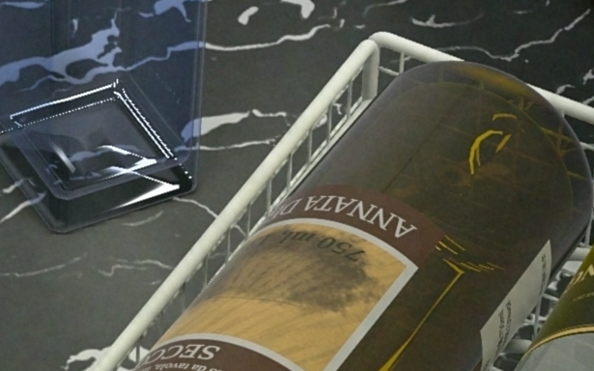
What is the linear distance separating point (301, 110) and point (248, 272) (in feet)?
1.08

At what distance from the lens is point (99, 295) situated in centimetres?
121.5

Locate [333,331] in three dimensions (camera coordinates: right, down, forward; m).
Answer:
(0.009, 0.038, 0.945)

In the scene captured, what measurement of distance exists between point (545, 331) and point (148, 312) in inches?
4.23

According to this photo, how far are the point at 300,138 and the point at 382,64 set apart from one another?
268mm

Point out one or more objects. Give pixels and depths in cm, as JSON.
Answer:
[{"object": "blue bottle", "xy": [62, 81], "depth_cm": 119.1}]

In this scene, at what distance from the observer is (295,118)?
4.226 ft

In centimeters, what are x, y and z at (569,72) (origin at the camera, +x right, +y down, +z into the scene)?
(9.7, -4.0, 131.5)

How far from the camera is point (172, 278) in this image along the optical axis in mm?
1000

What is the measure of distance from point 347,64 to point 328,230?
0.357 ft

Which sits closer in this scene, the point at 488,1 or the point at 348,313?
the point at 348,313

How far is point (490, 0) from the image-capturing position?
1345mm

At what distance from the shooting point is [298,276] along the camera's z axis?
0.96 metres

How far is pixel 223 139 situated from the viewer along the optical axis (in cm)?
127.7

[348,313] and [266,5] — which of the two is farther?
[266,5]

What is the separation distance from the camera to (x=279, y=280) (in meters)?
0.96

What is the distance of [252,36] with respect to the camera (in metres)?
1.32
